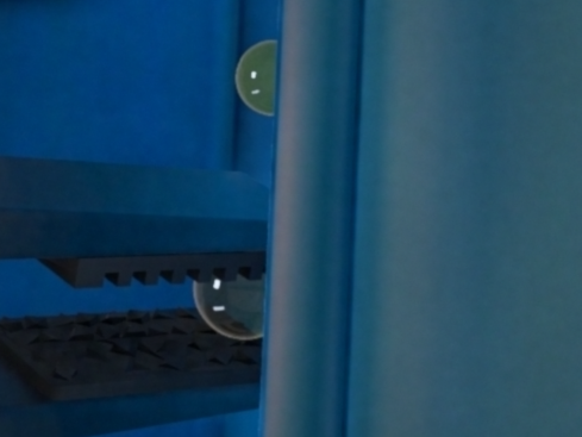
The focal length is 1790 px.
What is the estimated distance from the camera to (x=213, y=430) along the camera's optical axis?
1.251 feet

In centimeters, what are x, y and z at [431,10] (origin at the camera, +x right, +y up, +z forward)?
(1.5, 2.3, 19.5)

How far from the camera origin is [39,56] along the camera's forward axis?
37.3 cm

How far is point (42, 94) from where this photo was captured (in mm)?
373

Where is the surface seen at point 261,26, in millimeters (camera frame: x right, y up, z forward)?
(-6, 40, 378)

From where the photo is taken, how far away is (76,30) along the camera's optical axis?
1.235 ft

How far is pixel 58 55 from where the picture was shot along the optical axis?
14.75 inches

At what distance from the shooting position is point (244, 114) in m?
0.38

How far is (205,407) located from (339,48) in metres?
0.07

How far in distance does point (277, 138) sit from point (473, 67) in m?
0.02

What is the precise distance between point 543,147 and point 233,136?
7.58 inches

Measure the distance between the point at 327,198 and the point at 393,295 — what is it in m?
0.01

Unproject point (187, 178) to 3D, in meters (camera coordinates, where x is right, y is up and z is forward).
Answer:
(-0.014, 0.006, 0.247)

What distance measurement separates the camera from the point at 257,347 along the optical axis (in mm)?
251

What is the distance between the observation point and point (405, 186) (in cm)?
19.3

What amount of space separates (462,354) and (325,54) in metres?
0.04

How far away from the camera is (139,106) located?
380mm
